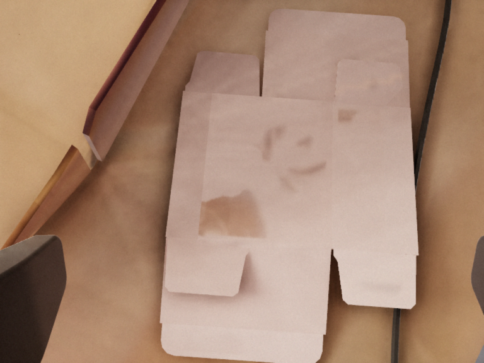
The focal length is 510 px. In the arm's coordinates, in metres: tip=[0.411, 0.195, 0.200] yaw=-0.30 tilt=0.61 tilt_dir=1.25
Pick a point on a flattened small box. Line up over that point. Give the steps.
Flattened small box: at (263, 180)
Where the gripper would land: (247, 288)
Offset right in the picture ~ 0.008 m
Offset up in the picture ~ 0.055 m
Picture right, in the arm's axes = (cos(yaw), sin(yaw)) = (cos(-0.30), sin(-0.30)) = (0.955, -0.296)
Picture up, in the arm's axes = (-sin(yaw), cos(yaw)) = (0.296, 0.955)
Move = offset right * picture right + offset up * picture up = 0.008 * (0.955, -0.296) + 0.055 * (0.296, 0.955) = (0.024, 0.050) m
New position = tip + move = (0.411, 0.195) + (0.024, 0.050) = (0.435, 0.245) m
Length of the move = sqrt(0.024**2 + 0.050**2) = 0.055 m
Lined up already (within 0.02 m)? 0.055 >= 0.02, so no
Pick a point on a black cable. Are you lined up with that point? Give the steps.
Black cable: at (418, 161)
Where the gripper would land: (247, 288)
Offset right in the picture ~ 0.090 m
Offset up in the picture ~ 0.067 m
Picture right, in the arm's axes = (cos(yaw), sin(yaw)) = (cos(-0.30), sin(-0.30)) = (0.955, -0.296)
Picture up, in the arm's axes = (-sin(yaw), cos(yaw)) = (0.296, 0.955)
Move = offset right * picture right + offset up * picture up = 0.090 * (0.955, -0.296) + 0.067 * (0.296, 0.955) = (0.106, 0.037) m
New position = tip + move = (0.411, 0.195) + (0.106, 0.037) = (0.517, 0.232) m
Length of the move = sqrt(0.106**2 + 0.037**2) = 0.112 m
Lined up (within 0.02 m)? 0.112 >= 0.02, so no
